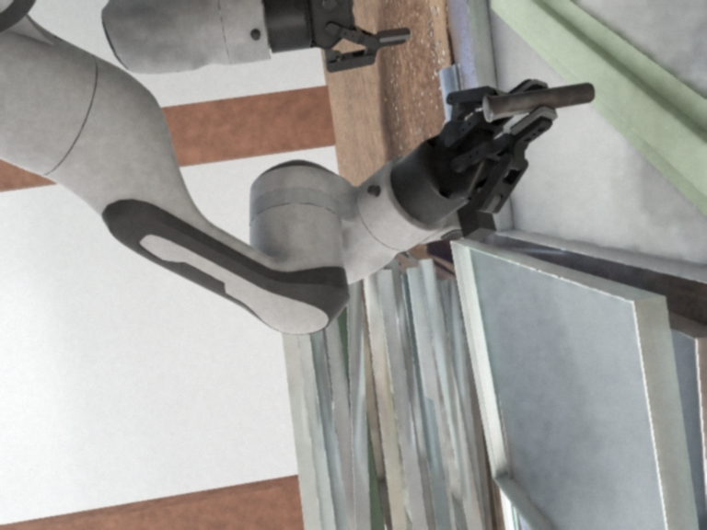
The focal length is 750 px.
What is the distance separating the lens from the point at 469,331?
1.21m

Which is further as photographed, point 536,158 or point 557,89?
point 536,158

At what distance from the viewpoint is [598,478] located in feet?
2.71

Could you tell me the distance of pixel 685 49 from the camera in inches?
22.33

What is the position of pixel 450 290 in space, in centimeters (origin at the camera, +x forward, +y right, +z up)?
(142.9, 18.5, -4.8)

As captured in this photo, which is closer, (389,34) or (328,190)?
(328,190)

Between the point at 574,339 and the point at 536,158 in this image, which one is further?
the point at 536,158

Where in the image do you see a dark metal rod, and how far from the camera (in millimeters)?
(524, 105), 646 millimeters

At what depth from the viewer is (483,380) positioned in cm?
122.1

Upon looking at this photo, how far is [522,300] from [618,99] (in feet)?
1.19

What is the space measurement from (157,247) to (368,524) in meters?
0.95

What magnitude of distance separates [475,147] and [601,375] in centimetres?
26.8

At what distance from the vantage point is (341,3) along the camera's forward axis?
2.803 ft

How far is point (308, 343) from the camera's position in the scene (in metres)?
1.40

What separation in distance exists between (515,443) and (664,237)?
1.965 feet

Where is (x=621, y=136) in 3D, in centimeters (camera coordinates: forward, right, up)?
(69.5, 24.8, 11.9)

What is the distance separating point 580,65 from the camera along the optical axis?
73.5 cm

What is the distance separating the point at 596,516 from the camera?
857 mm
